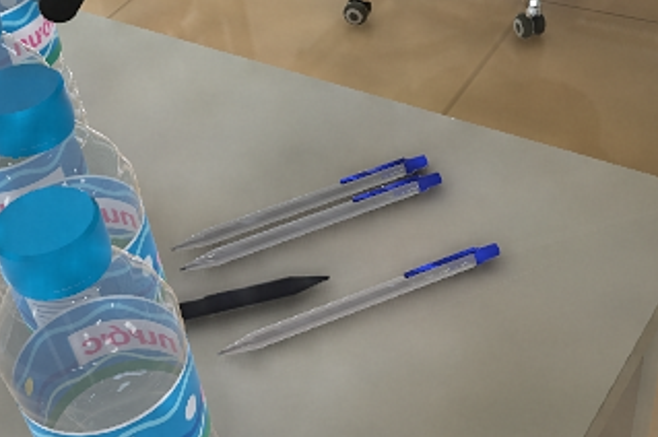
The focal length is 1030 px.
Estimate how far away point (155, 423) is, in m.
0.318
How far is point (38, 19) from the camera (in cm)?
51.8
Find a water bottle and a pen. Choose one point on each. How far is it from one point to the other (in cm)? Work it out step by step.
Water bottle: pixel (135, 394), depth ≈ 30.4 cm
Pen: pixel (285, 229), depth ≈ 50.6 cm
Offset across the image ≈ 6.2 cm
Depth offset = 50.6 − 30.4 = 20.2 cm
Distance = √(offset across the image² + depth offset²) = √(6.2² + 20.2²) = 21.1 cm
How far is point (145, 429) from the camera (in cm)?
31.6
